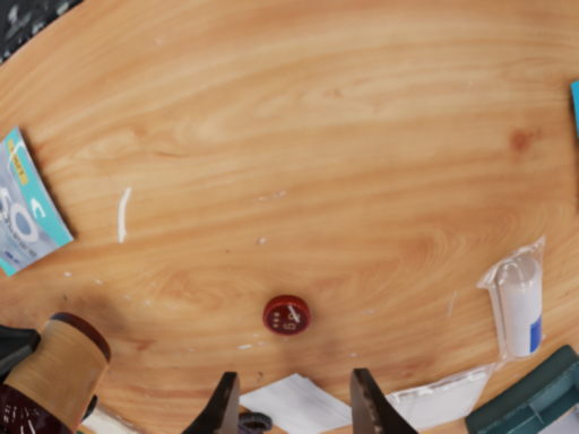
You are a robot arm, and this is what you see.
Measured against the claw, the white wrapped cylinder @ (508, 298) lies right.
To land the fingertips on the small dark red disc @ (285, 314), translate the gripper 0 cm to the left, 2 cm up and 4 cm forward.
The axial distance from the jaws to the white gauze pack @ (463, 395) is 6 cm.
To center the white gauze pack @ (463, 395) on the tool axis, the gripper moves 15 cm to the right and 8 cm down.
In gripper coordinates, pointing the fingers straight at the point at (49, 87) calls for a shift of 12 cm to the left and 15 cm up.
